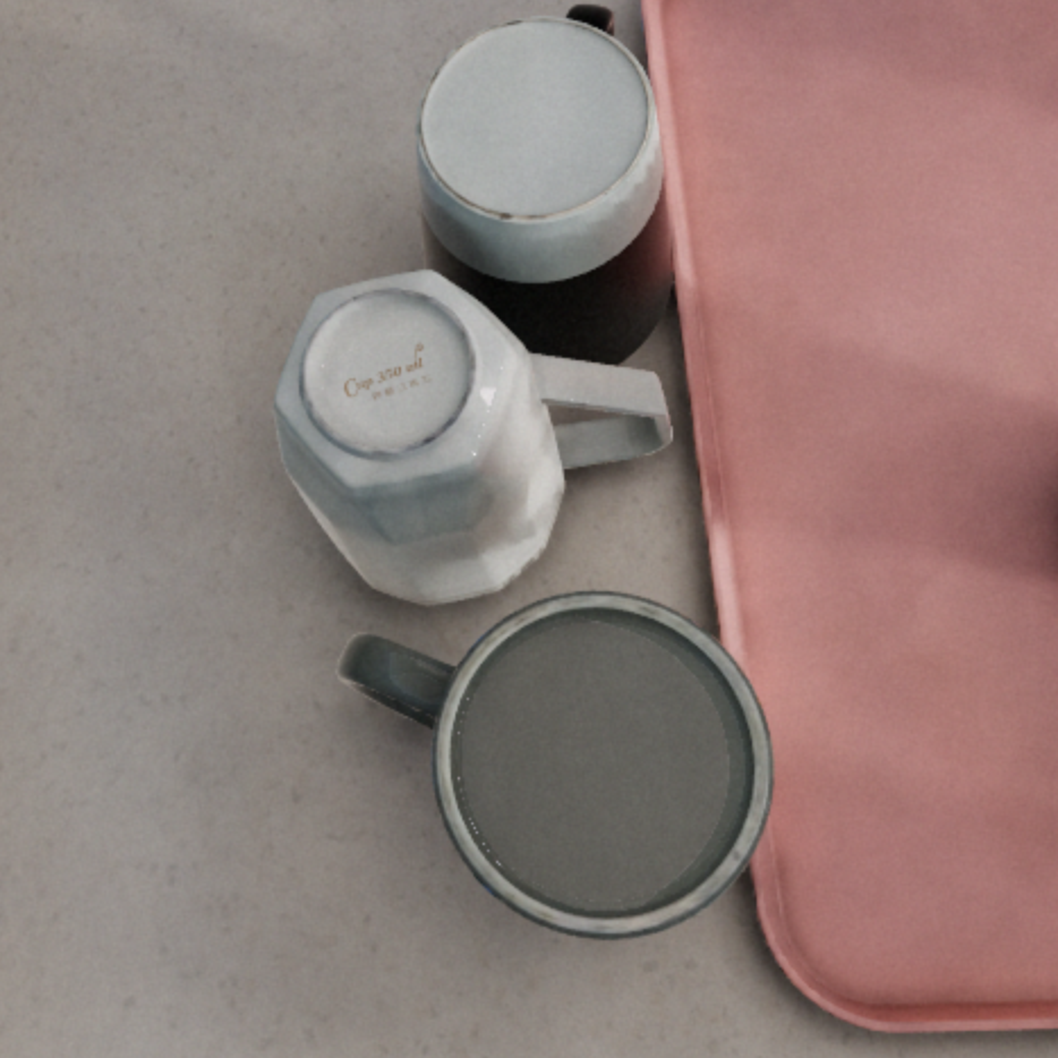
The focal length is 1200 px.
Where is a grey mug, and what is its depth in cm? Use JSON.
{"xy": [662, 748], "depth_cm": 27.3}
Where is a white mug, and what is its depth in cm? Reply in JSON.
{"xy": [365, 408], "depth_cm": 31.4}
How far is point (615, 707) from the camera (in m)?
0.277
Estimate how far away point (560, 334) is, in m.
0.386
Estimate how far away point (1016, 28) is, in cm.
43.6
